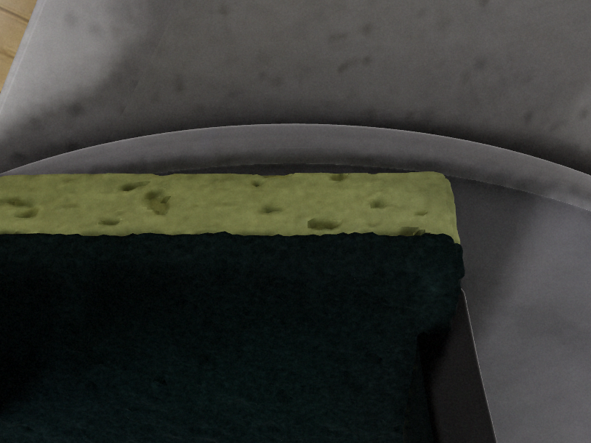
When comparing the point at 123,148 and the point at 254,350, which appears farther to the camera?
the point at 123,148

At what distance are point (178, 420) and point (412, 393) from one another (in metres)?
0.033

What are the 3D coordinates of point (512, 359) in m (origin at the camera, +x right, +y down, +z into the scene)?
(0.046, 0.030, 0.190)

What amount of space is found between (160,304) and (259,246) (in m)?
0.014

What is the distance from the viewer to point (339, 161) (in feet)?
0.458

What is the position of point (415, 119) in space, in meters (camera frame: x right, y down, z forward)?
(0.021, -0.018, 0.157)

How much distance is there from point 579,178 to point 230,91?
6.1cm

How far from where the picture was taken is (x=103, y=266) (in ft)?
0.339

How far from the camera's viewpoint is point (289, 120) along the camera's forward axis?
157 millimetres

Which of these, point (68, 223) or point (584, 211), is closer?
point (68, 223)

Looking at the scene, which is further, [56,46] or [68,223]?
[56,46]

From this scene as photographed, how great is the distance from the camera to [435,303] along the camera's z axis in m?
0.108

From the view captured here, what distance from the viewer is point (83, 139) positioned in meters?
0.159

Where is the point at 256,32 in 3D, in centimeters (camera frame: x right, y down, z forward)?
(-0.6, -3.1, 14.6)

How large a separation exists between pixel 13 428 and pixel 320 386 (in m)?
0.044

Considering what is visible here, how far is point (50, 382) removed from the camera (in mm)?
118

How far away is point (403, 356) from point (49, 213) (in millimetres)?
48

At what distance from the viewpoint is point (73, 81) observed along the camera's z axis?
15.1 centimetres

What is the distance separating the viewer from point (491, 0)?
143 mm

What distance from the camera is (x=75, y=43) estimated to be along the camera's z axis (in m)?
0.147

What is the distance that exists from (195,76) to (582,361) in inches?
4.09
